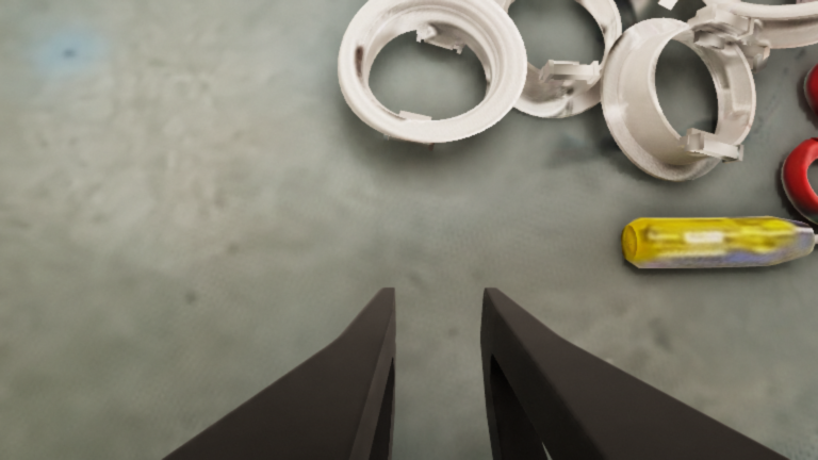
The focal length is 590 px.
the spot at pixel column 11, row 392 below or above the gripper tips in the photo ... below
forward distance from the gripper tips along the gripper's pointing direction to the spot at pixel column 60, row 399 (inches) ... 1.6
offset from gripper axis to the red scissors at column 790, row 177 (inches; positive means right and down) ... (5.5, 0.6)
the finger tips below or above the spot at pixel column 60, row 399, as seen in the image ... above
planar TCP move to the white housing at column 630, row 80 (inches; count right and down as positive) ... (2.8, -0.8)
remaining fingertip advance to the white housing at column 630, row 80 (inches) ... 4.2
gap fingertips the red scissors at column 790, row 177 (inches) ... 6.9
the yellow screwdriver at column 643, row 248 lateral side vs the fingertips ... right
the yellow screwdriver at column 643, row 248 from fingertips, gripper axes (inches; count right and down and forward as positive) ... (3.0, 1.2, 3.0)
